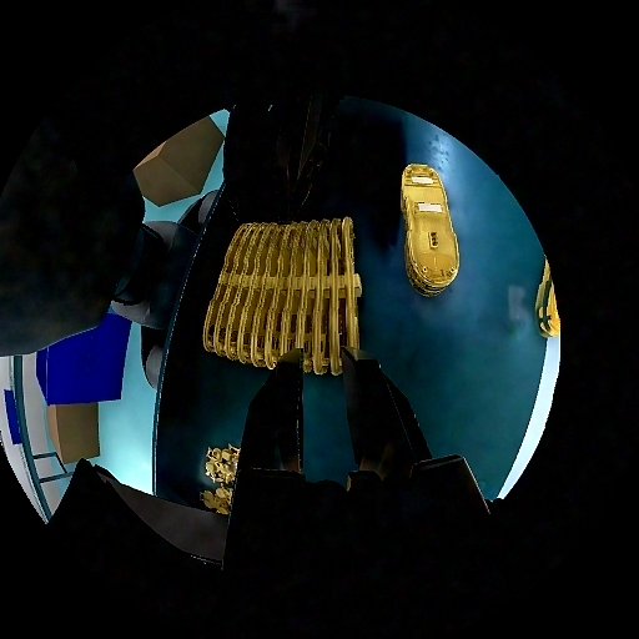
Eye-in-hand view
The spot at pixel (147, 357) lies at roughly 25.3 centimetres from the camera.
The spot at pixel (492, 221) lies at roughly 14.1 centimetres from the camera.
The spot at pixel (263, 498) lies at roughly 2.3 centimetres from the camera.
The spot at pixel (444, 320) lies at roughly 14.2 centimetres from the camera.
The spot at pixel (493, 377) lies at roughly 12.8 centimetres from the camera.
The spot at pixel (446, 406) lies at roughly 13.3 centimetres from the camera.
